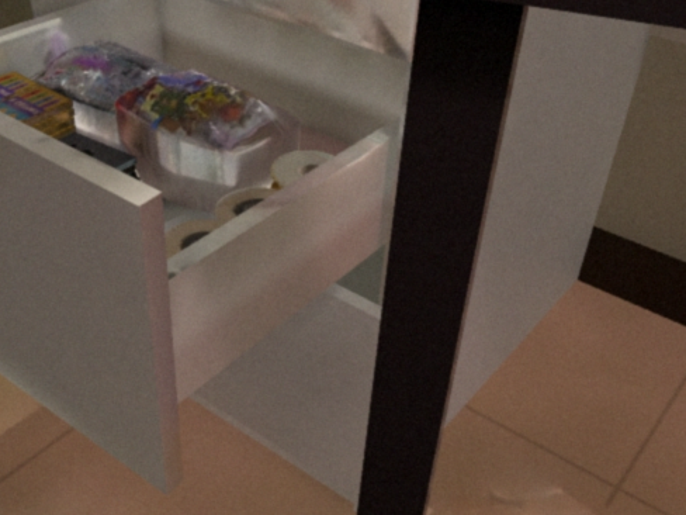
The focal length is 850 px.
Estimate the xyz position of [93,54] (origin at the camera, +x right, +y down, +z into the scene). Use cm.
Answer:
(-26.7, -21.7, 91.0)

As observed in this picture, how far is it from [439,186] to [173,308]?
257mm

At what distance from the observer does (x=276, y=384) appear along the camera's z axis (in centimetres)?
97.6

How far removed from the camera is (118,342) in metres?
0.561

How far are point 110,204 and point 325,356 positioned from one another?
44.4 centimetres

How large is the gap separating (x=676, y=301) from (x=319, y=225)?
843 mm

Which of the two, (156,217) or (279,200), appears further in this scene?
(279,200)

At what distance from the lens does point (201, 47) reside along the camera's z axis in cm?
105.0

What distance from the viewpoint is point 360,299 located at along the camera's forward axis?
2.771 ft

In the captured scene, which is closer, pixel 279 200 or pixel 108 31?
pixel 279 200

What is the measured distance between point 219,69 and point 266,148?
27.7cm

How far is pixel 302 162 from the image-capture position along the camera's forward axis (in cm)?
78.8

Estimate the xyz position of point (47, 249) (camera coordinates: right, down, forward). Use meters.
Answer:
(-0.198, -0.005, 0.562)

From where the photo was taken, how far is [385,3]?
2.159ft

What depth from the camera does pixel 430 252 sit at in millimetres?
422

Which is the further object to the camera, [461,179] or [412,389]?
[412,389]

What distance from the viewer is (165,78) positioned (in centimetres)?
82.4

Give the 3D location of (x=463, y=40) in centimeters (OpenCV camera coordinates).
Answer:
(5.0, -9.0, 35.9)

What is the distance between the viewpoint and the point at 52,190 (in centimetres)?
52.3

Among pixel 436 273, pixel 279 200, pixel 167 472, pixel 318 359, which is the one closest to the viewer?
pixel 436 273

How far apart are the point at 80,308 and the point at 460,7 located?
343mm

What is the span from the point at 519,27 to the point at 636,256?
108.5 centimetres

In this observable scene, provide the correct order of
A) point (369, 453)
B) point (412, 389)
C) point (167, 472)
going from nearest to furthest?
point (412, 389)
point (369, 453)
point (167, 472)
